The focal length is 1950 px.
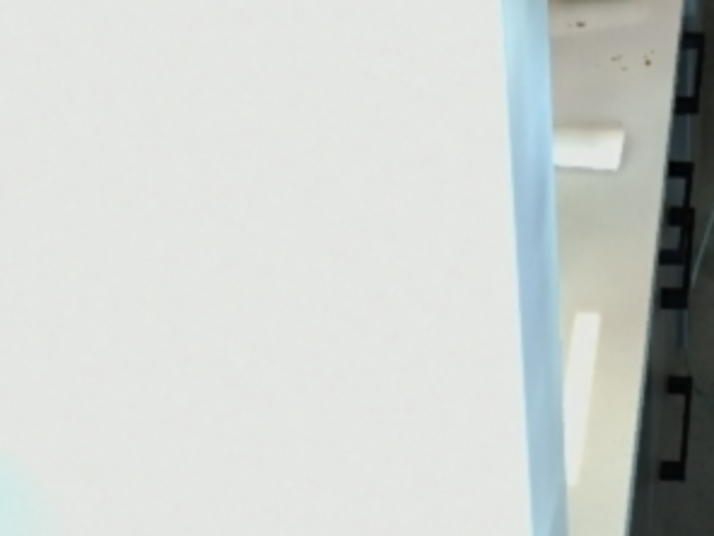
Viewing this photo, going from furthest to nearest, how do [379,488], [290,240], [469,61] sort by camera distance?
1. [379,488]
2. [290,240]
3. [469,61]

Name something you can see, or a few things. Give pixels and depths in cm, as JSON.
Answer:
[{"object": "folded white paper", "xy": [584, 143], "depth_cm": 235.0}]

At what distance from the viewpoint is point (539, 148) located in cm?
101.5

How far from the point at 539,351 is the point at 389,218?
14.4cm

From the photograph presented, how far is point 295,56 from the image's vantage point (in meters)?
0.918

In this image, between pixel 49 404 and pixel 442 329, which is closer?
pixel 442 329

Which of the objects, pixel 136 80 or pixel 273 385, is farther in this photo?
pixel 273 385

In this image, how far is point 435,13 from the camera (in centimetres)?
89.1

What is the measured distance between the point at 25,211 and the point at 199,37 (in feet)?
0.473

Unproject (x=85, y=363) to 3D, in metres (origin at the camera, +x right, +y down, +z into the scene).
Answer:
(-0.144, 0.051, 1.051)

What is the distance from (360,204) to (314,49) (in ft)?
0.281

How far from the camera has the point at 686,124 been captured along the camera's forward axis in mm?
3013

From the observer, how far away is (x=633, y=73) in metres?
2.512

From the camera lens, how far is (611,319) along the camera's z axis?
6.829 ft

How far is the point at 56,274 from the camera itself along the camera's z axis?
3.343ft

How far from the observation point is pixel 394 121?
0.928 m

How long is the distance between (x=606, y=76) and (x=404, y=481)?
60.11 inches

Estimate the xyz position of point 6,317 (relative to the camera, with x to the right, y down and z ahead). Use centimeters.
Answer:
(-18.3, 2.6, 104.2)
